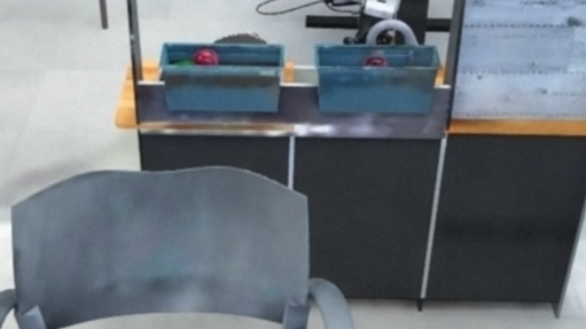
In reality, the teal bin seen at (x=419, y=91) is 0.14 m wide.
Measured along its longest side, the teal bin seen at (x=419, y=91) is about 0.24 m.
